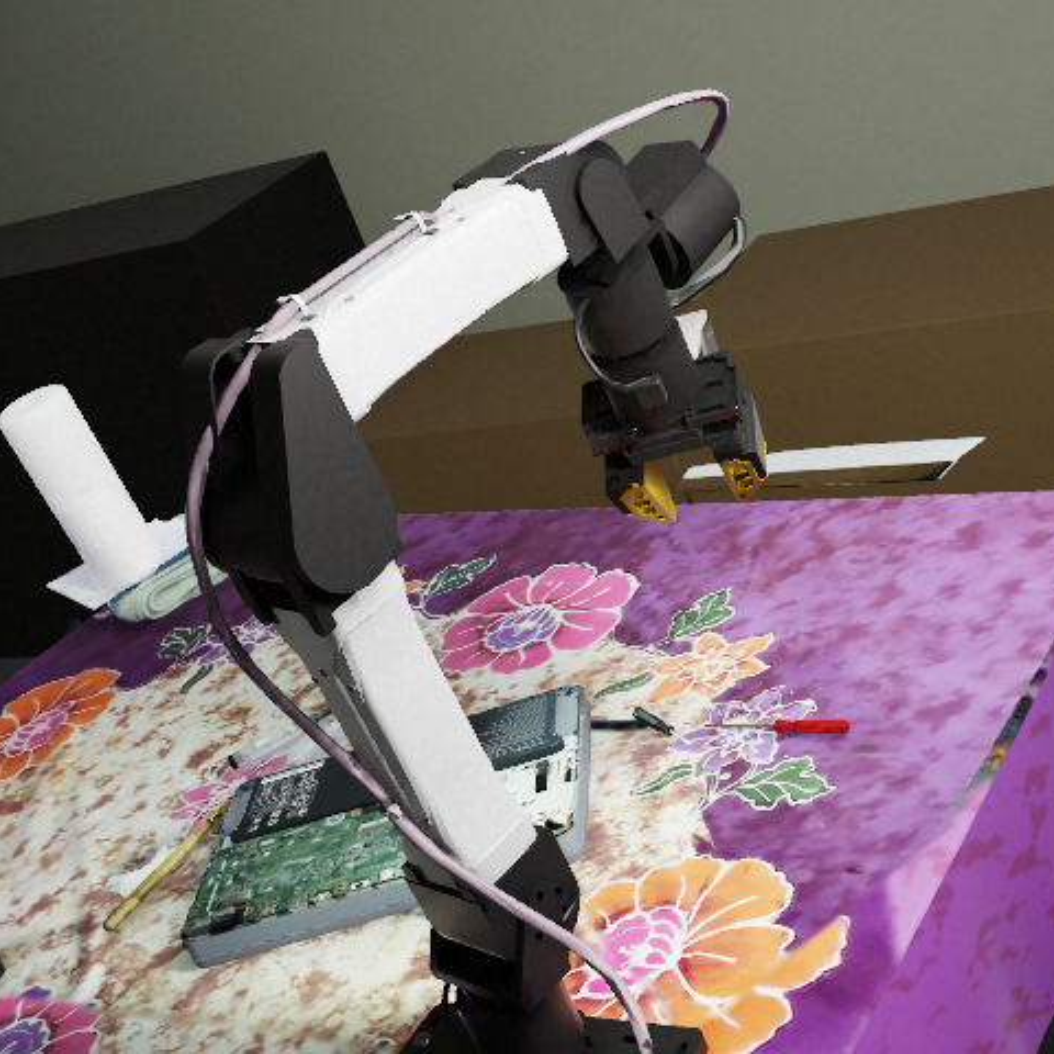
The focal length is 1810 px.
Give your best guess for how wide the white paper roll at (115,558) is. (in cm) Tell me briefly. Around 7 cm, I'd say.
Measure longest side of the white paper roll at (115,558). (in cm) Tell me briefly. Estimated 23 cm.
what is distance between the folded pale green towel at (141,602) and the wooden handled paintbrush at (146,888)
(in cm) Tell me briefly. I'd say 57 cm.
